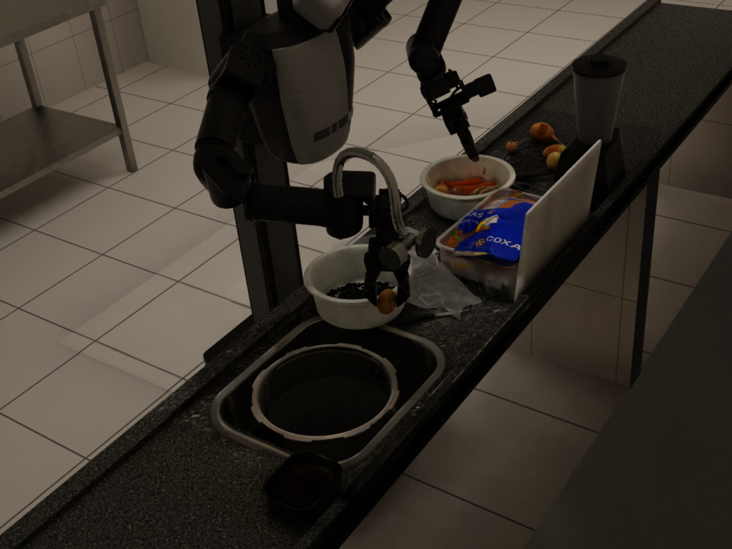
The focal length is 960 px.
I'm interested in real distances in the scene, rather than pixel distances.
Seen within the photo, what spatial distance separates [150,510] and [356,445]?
42.5 centimetres

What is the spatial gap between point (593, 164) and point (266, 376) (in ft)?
3.09

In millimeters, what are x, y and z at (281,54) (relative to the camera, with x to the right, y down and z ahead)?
(-190, -493, 2160)

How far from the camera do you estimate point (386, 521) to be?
2.72 metres

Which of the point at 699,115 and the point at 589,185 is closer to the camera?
the point at 589,185

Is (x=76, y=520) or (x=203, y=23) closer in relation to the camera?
(x=76, y=520)

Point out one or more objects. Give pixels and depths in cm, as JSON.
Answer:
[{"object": "blender jug", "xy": [598, 104], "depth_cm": 247.1}, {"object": "translucent white plastic tub", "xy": [486, 284], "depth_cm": 226.5}]

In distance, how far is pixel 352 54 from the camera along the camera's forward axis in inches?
92.13

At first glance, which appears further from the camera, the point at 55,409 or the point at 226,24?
the point at 55,409

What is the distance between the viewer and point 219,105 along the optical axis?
2038mm

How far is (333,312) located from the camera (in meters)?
2.18

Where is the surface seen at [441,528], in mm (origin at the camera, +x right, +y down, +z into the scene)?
(211, 707, 2681)

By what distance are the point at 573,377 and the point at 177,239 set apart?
1.85m

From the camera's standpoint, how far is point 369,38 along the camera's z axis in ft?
8.00

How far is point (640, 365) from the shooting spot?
317.0cm

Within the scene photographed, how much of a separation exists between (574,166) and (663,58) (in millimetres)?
1436

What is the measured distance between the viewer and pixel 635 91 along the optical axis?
126.04 inches

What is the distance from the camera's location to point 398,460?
184.6 cm
